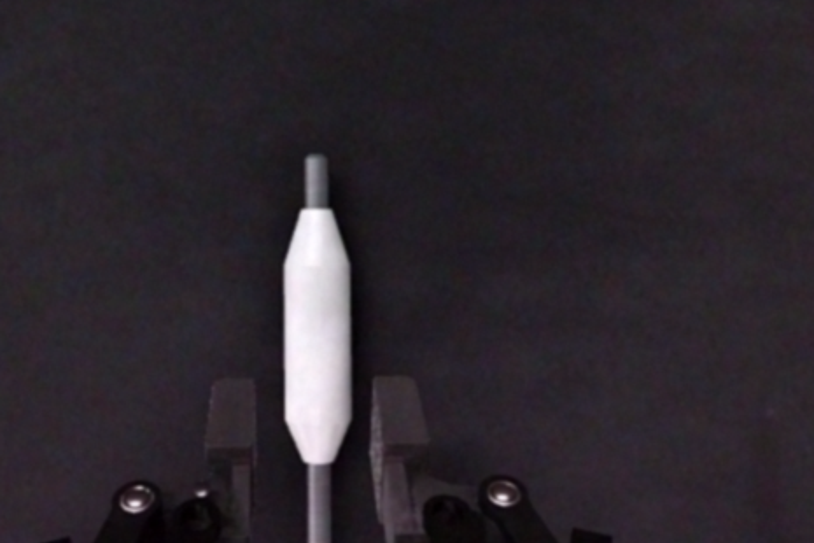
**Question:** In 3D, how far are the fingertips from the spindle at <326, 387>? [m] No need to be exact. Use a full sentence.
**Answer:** Measured from the fingertips, the spindle at <326, 387> is 0.01 meters away.

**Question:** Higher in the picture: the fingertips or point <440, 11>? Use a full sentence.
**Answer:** Point <440, 11> is higher in the picture.

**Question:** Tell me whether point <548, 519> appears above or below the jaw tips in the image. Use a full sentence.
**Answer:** In the image, point <548, 519> is below the jaw tips.

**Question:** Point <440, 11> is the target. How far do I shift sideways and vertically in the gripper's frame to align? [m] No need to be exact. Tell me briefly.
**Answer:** Shift 0.03 meters right and 0.06 meters up.

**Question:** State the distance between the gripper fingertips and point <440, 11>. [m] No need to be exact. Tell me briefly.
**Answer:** The distance from the fingertips to point <440, 11> is 0.09 meters.

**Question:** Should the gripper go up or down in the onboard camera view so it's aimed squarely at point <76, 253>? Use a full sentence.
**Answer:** In this camera frame, the fingers aim at point <76, 253> once they move up.

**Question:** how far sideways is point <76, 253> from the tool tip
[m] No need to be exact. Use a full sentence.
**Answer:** The arm's lateral step to align the jaws with point <76, 253> is 0.05 meters left.

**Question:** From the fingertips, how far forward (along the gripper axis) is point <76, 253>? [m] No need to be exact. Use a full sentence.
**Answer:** The remaining forward travel before the fingers are even with point <76, 253> is 0.03 meters.

